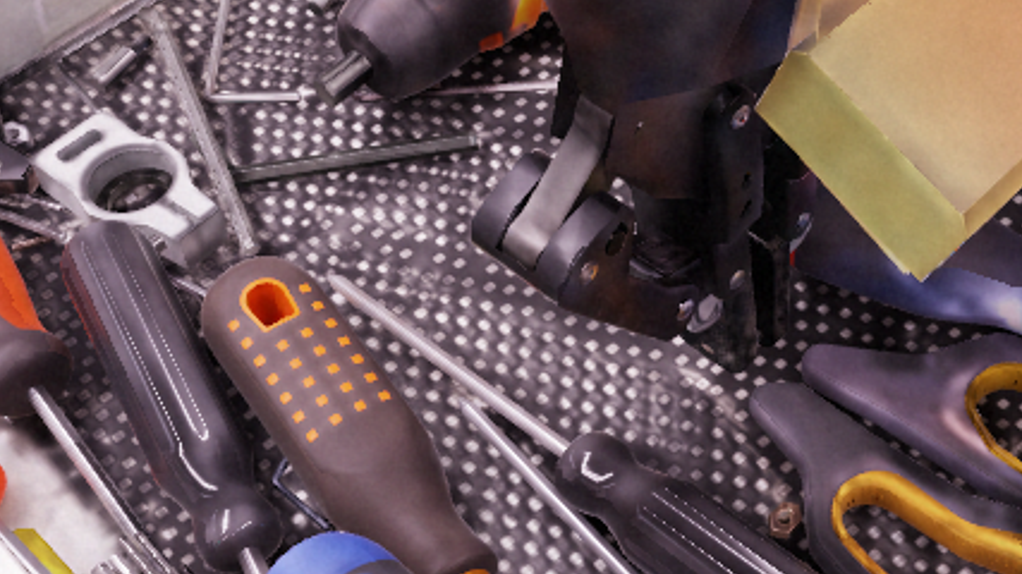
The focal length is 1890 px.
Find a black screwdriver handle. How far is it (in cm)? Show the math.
Location: (128, 326)
Edge pixels: (132, 429), (222, 385)
Size in the image = sqrt((222 - 132)^2 + (429 - 385)^2) = 100 px
Real size ≈ 2.4 cm
Depth = focal length * real size / size in the image = 1890 * 2.4 / 100 = 45.4 cm
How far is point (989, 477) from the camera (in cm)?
43.9
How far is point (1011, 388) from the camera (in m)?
0.462
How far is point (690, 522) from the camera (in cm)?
41.7
